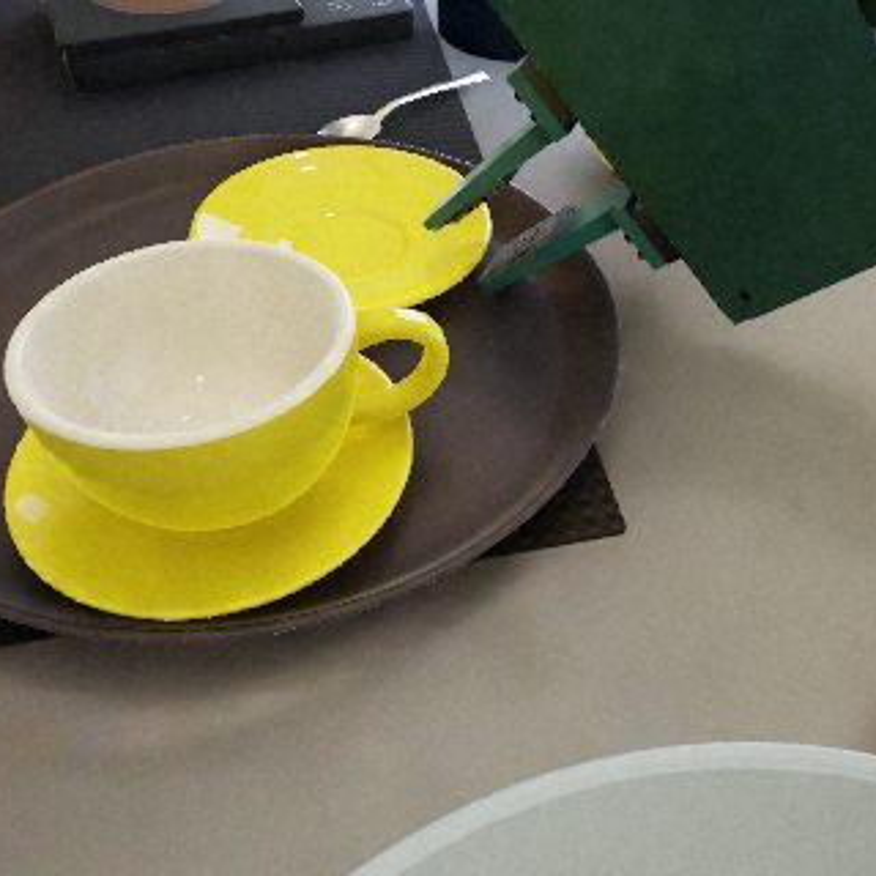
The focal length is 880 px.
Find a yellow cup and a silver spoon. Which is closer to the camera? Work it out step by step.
Yellow cup: pixel (203, 376), depth ≈ 30.2 cm
Silver spoon: pixel (346, 127), depth ≈ 46.7 cm
Depths: 30.2 < 46.7
Closer to the camera: yellow cup
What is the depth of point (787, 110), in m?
0.26
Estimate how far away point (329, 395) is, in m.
0.24
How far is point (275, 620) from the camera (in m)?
0.25
